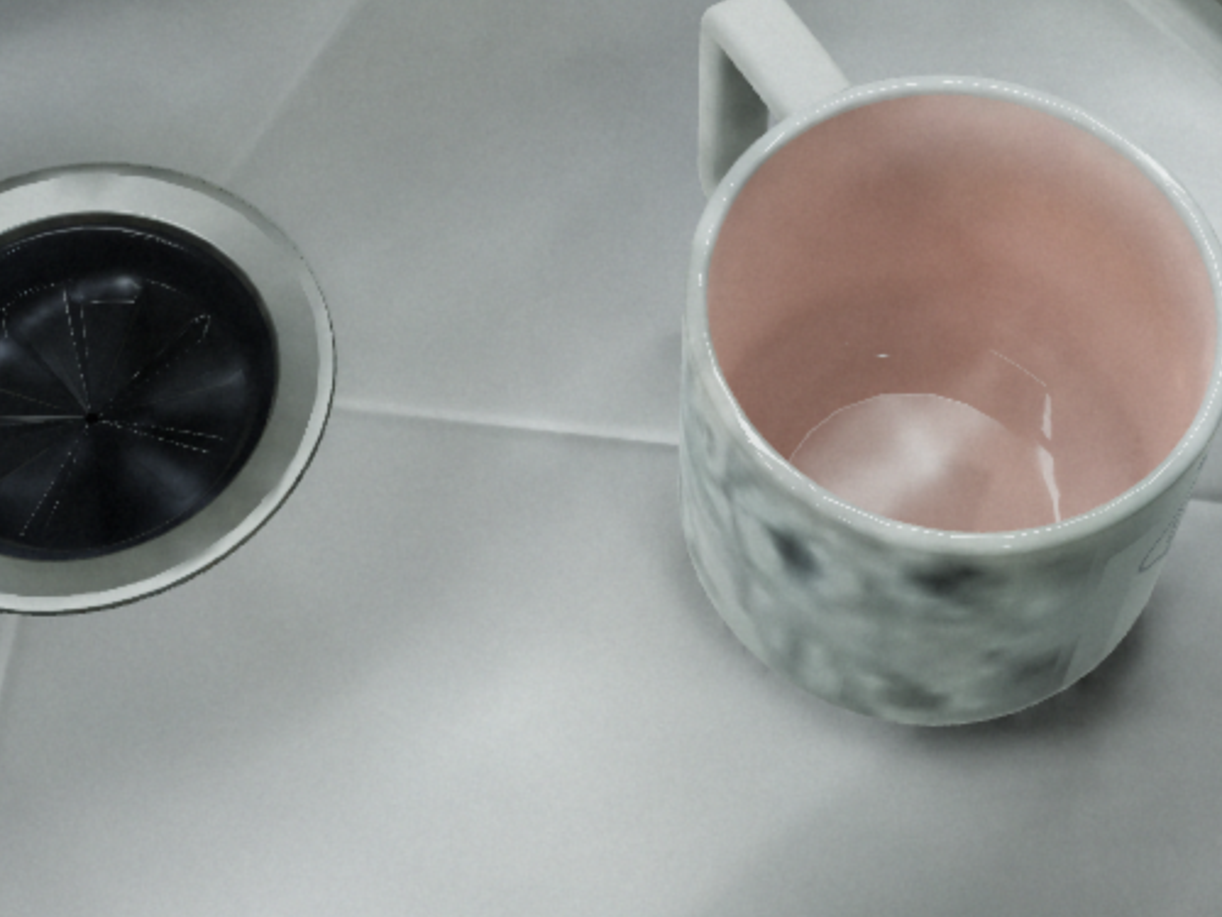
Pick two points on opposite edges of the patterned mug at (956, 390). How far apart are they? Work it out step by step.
Physical size ≈ 12.6 cm
Edges: (935, 726), (977, 78)
Size in the image = √((977 − 935)² + (726 − 78)²) = 649 px
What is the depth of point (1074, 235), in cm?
51.2
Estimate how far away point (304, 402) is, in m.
0.559
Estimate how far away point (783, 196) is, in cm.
49.8
